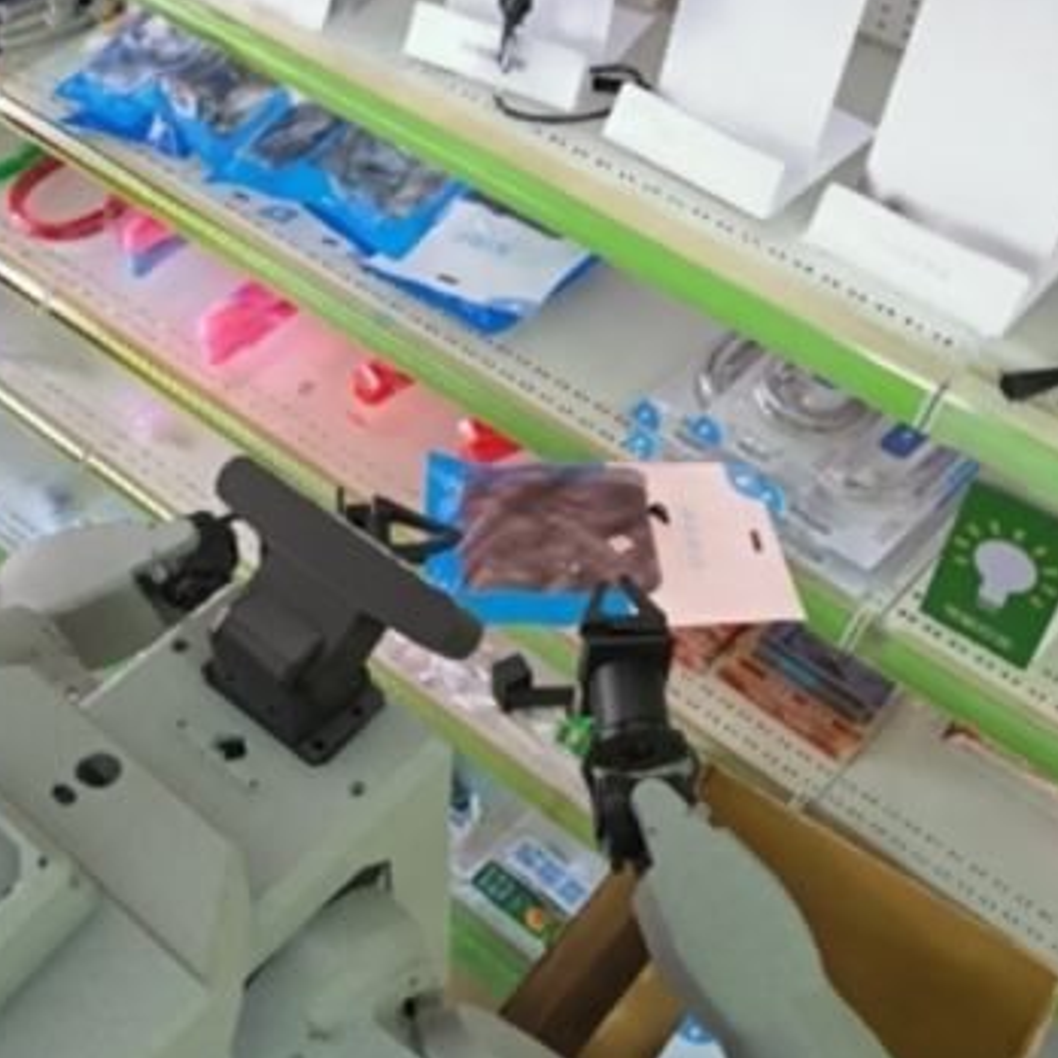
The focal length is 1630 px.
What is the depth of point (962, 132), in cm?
124.1
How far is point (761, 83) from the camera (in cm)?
133.3
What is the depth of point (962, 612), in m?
1.389
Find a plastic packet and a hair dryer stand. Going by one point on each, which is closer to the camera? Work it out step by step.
Plastic packet: pixel (722, 524), depth ≈ 136.0 cm
Hair dryer stand: pixel (1013, 25), depth ≈ 117.7 cm
Depths: 117.7 < 136.0
Closer: hair dryer stand
